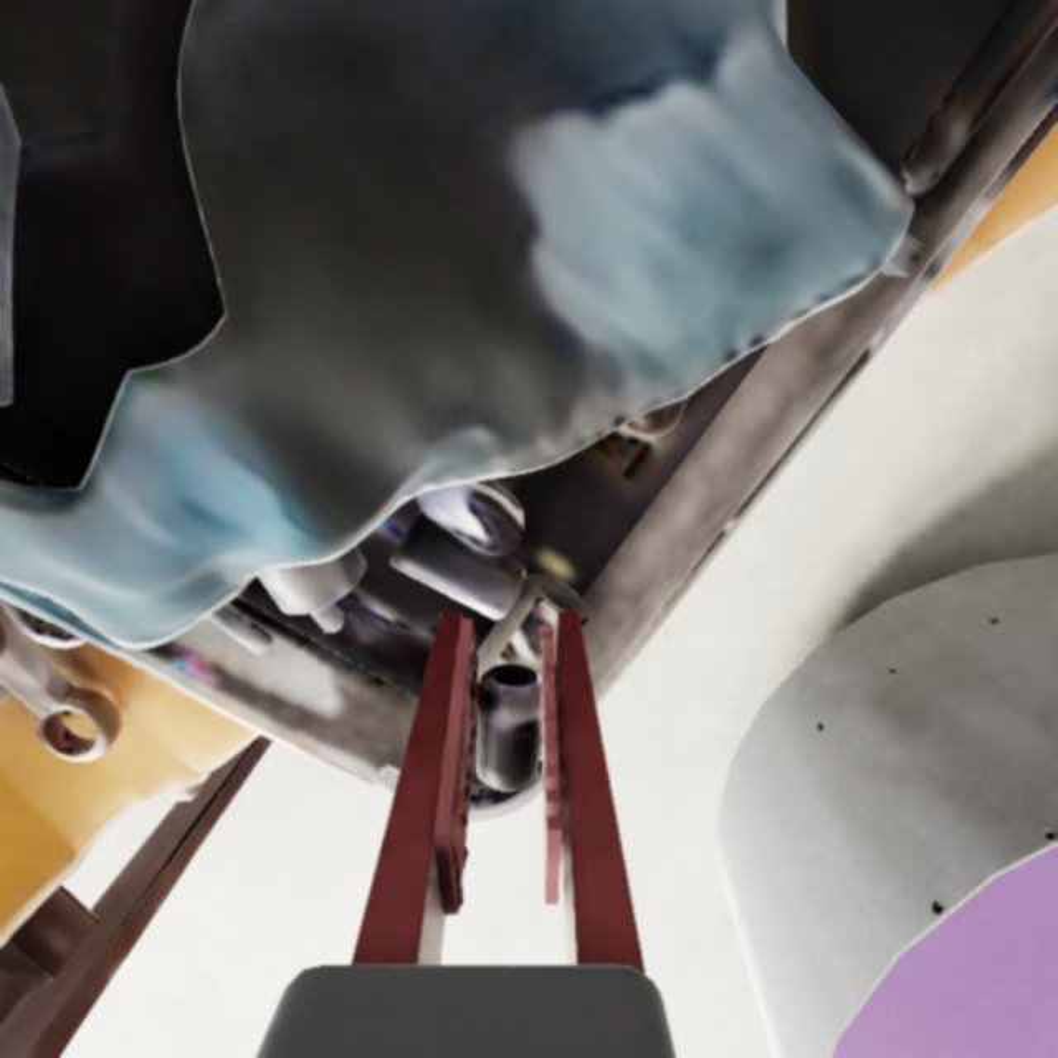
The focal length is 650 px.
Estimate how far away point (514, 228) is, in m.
0.149
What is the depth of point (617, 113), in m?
0.132
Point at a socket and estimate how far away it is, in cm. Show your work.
Position in the image: (511, 696)
Endpoints: (506, 790), (511, 664)
Size in pixels = sqrt((511 - 506)^2 + (790 - 664)^2) = 126 px
Actual size: about 2.4 cm
Distance = focal length * actual size / size in pixels = 650 * 2.4 / 126 = 12.4 cm
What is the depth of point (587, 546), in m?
0.195
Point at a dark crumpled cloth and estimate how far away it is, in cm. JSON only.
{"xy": [410, 161], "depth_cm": 15.1}
